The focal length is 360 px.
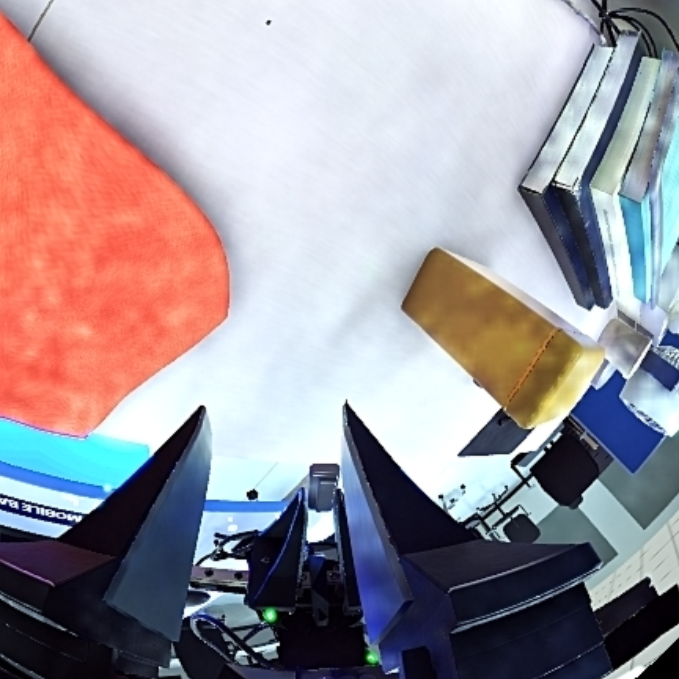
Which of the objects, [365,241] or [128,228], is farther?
[365,241]

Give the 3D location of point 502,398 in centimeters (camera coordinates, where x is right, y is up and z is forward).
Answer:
(9.3, -3.6, 18.8)

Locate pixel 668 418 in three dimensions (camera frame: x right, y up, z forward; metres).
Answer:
(0.726, -0.210, 0.539)

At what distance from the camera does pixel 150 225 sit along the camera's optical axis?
0.128 metres

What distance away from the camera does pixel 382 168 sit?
18.9cm

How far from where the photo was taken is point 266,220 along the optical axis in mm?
179

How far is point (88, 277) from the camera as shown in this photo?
4.39 inches

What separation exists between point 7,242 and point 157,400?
0.152m

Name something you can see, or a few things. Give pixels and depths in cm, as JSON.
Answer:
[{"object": "orange rag", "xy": [19, 200], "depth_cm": 8.6}, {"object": "yellow canister", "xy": [488, 330], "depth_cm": 20.0}]

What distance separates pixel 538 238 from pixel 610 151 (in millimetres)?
115

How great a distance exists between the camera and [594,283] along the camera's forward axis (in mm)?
347

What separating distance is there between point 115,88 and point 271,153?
84 mm

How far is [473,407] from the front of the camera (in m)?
0.450

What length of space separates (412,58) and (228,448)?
312 mm

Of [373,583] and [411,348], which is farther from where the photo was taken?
[411,348]

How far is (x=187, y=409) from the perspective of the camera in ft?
0.772

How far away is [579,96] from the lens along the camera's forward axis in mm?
210

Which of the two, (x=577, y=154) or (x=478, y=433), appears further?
(x=478, y=433)
